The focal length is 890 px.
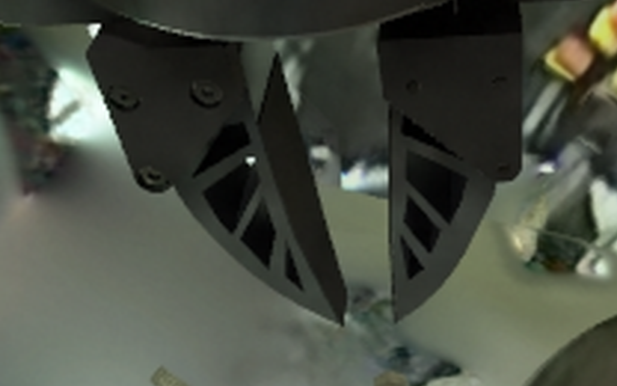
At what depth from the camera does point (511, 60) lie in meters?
0.154

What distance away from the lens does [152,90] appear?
16.9 cm

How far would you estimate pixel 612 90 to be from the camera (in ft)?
0.926

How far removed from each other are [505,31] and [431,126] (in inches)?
0.89

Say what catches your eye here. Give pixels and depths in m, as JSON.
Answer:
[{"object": "bolt", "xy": [393, 381], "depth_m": 0.242}]

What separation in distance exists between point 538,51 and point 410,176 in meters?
0.112

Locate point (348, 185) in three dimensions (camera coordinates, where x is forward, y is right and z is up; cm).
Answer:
(30.9, 1.4, 0.2)

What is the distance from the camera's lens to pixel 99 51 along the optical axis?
0.165 m

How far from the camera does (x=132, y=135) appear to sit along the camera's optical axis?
17.6 cm

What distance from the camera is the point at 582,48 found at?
0.274 metres

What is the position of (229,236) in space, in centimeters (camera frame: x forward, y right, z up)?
(20.1, -1.7, -1.0)

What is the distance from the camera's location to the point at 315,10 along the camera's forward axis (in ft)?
0.444

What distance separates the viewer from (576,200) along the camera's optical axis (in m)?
0.307
